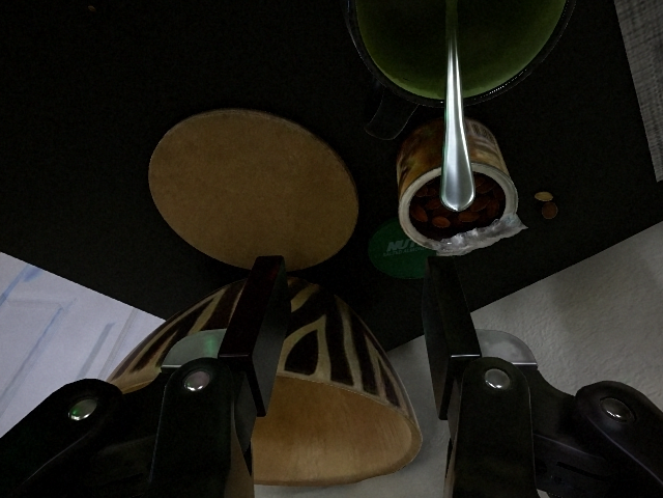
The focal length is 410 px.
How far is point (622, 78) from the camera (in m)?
0.290
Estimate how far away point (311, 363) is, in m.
0.308
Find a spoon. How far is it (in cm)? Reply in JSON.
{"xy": [456, 149], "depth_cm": 18.2}
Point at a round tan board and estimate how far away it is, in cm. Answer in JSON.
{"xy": [297, 191], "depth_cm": 35.9}
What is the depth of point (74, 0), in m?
0.262
